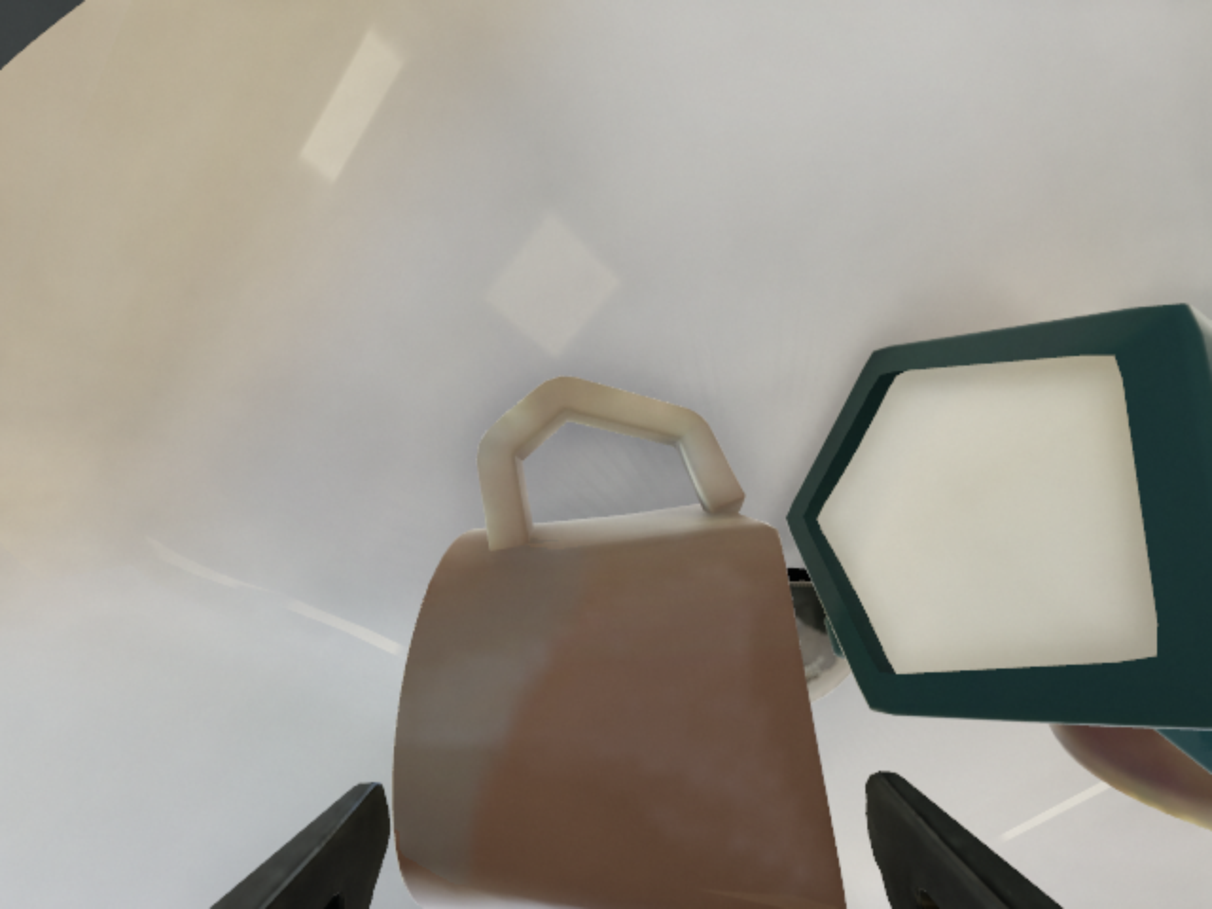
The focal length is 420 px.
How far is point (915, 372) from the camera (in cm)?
11.4
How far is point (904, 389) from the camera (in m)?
0.115
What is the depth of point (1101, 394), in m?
0.076
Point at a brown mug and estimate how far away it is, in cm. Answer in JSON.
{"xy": [563, 682], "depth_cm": 7.2}
